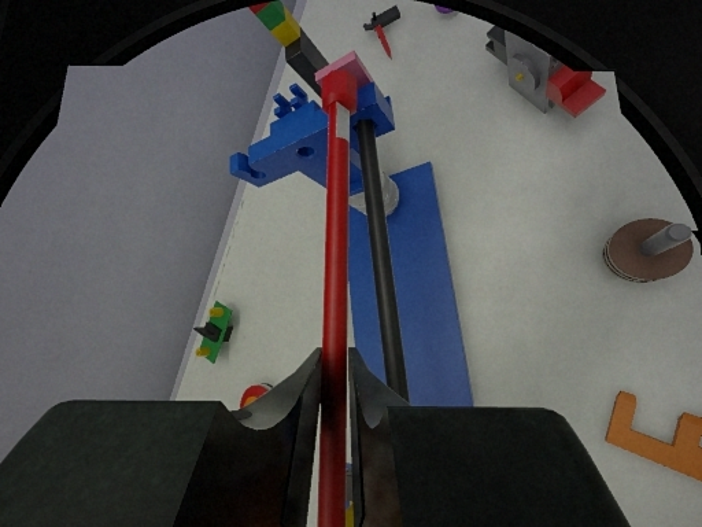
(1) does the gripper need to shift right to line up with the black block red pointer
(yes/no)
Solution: Yes.
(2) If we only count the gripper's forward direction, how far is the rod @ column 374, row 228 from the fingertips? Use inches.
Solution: 2.8
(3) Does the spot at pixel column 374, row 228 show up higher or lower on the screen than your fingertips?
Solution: Higher.
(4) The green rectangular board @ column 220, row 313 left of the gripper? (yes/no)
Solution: Yes.
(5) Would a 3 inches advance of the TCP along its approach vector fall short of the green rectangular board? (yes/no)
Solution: Yes.
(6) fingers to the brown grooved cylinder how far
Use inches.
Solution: 8.3
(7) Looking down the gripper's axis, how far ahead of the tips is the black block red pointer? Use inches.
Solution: 16.7
